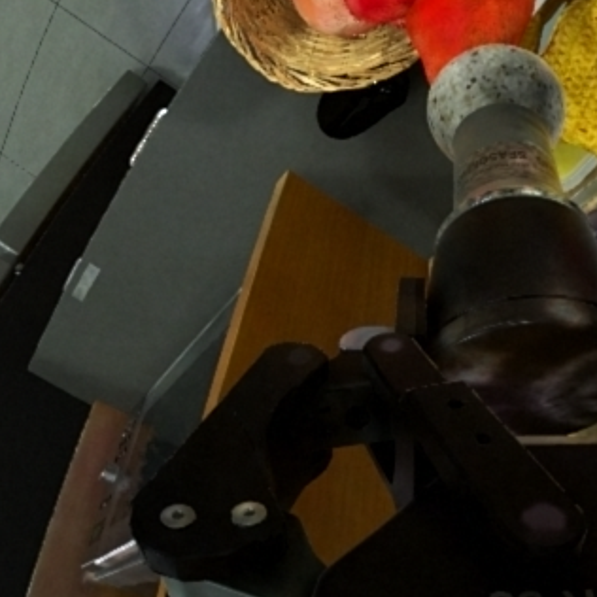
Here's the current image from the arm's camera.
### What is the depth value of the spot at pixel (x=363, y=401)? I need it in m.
0.121

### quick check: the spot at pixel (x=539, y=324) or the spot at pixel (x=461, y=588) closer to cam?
spot at pixel (x=461, y=588)

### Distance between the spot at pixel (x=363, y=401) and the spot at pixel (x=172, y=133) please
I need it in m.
0.450

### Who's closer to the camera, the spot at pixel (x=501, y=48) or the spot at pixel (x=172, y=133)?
spot at pixel (x=501, y=48)

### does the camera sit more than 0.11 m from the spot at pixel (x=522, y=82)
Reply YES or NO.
YES

